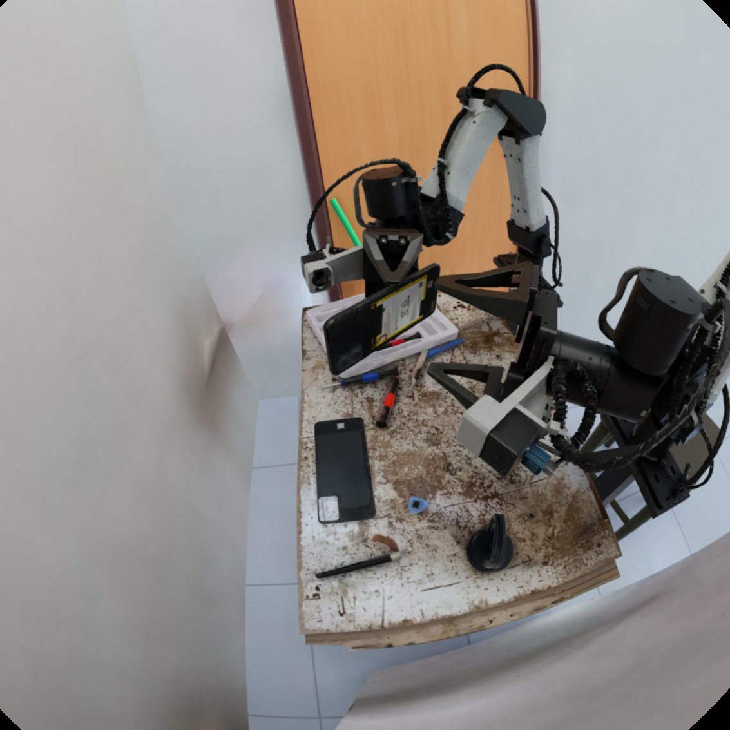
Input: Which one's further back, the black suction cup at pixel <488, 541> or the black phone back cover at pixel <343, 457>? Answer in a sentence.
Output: Seen from the camera, of the black suction cup at pixel <488, 541> and the black phone back cover at pixel <343, 457> the further one is the black phone back cover.
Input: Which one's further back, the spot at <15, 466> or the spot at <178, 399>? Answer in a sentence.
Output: Of the spot at <15, 466> and the spot at <178, 399>, the more remote from the camera is the spot at <178, 399>.
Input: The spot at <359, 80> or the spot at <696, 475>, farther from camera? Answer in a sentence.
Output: For the spot at <359, 80> versus the spot at <696, 475>, the deeper object is the spot at <359, 80>.
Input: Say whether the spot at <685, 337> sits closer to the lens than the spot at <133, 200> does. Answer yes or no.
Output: Yes
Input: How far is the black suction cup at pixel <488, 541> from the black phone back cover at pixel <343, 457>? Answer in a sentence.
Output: The direct distance between the black suction cup at pixel <488, 541> and the black phone back cover at pixel <343, 457> works out to 8.5 inches.
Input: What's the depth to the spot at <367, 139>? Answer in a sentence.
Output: The z-distance from the camera to the spot at <367, 139> is 31.1 inches.
